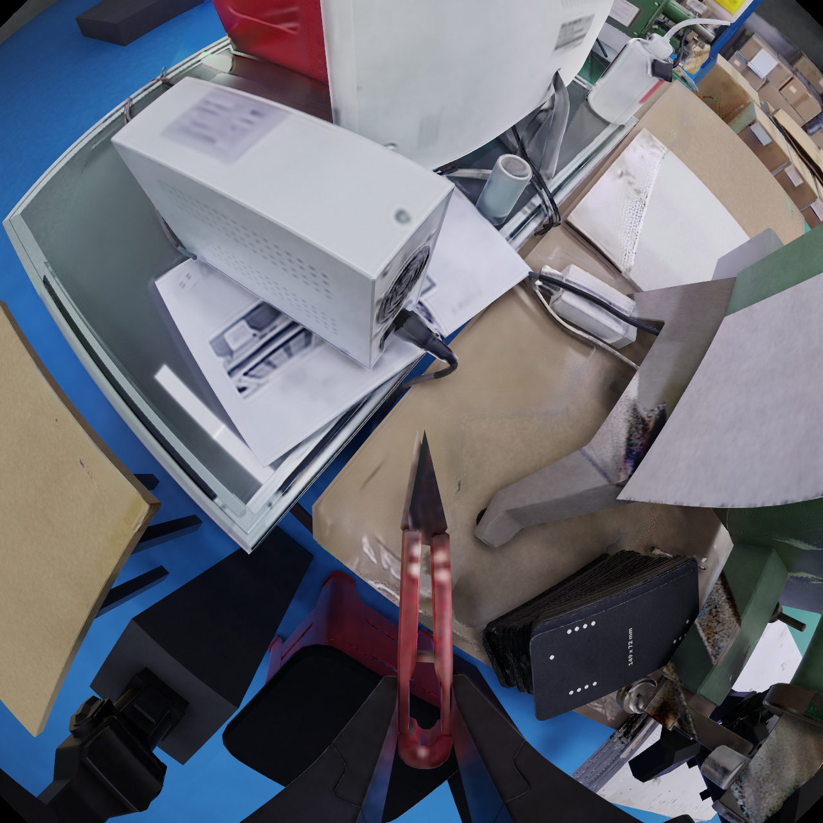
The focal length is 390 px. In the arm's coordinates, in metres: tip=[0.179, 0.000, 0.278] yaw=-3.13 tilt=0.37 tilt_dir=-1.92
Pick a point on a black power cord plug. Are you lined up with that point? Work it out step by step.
Black power cord plug: pixel (418, 335)
Spot straight below the gripper: (381, 542)
Offset right in the picture ~ 0.022 m
Offset up in the picture ~ 0.159 m
Picture right, in the arm's axes = (cos(yaw), sin(yaw)) = (cos(-3.13), sin(-3.13)) = (-1.000, -0.012)
Picture up, in the arm's axes = (-sin(yaw), cos(yaw)) = (0.012, -1.000)
Move = offset right * picture right + offset up * picture up = 0.022 * (-1.000, -0.012) + 0.159 * (0.012, -1.000) = (-0.020, -0.159) m
Target = tip + move = (0.179, 0.000) + (-0.020, -0.159) = (0.159, -0.159) m
Length of the move = sqrt((-0.020)**2 + (-0.159)**2) = 0.160 m
Lined up (within 0.02 m)? 0.160 >= 0.02, so no
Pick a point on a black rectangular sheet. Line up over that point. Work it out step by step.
Black rectangular sheet: pixel (573, 674)
Spot straight below the gripper: (381, 542)
Offset right in the picture ~ 0.115 m
Offset up in the picture ~ -0.077 m
Picture right, in the arm's axes = (cos(yaw), sin(yaw)) = (cos(-3.13), sin(-3.13)) = (-1.000, -0.012)
Picture up, in the arm's axes = (-sin(yaw), cos(yaw)) = (0.012, -1.000)
Move = offset right * picture right + offset up * picture up = 0.115 * (-1.000, -0.012) + (-0.077) * (0.012, -1.000) = (-0.116, 0.076) m
Target = tip + move = (0.179, 0.000) + (-0.116, 0.076) = (0.063, 0.076) m
Length of the move = sqrt((-0.116)**2 + 0.076**2) = 0.139 m
Lined up before the move (within 0.02 m)? 0.139 >= 0.02, so no
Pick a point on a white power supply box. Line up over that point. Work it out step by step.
White power supply box: pixel (364, 242)
Spot straight below the gripper: (381, 542)
Offset right in the picture ~ -0.019 m
Offset up in the picture ~ 0.163 m
Picture right, in the arm's axes = (cos(yaw), sin(yaw)) = (cos(-3.13), sin(-3.13)) = (-1.000, -0.012)
Picture up, in the arm's axes = (-sin(yaw), cos(yaw)) = (0.012, -1.000)
Move = offset right * picture right + offset up * picture up = -0.019 * (-1.000, -0.012) + 0.163 * (0.012, -1.000) = (0.021, -0.163) m
Target = tip + move = (0.179, 0.000) + (0.021, -0.163) = (0.200, -0.163) m
Length of the move = sqrt(0.021**2 + (-0.163)**2) = 0.164 m
Lined up before the move (within 0.02 m)? 0.164 >= 0.02, so no
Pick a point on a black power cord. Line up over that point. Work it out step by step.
Black power cord: pixel (392, 398)
Spot straight below the gripper: (381, 542)
Offset right in the picture ~ 0.011 m
Offset up in the picture ~ 0.129 m
Picture right, in the arm's axes = (cos(yaw), sin(yaw)) = (cos(-3.13), sin(-3.13)) = (-1.000, -0.012)
Picture up, in the arm's axes = (-sin(yaw), cos(yaw)) = (0.012, -1.000)
Move = offset right * picture right + offset up * picture up = 0.011 * (-1.000, -0.012) + 0.129 * (0.012, -1.000) = (-0.009, -0.129) m
Target = tip + move = (0.179, 0.000) + (-0.009, -0.129) = (0.170, -0.129) m
Length of the move = sqrt((-0.009)**2 + (-0.129)**2) = 0.129 m
Lined up before the move (within 0.02 m)? 0.129 >= 0.02, so no
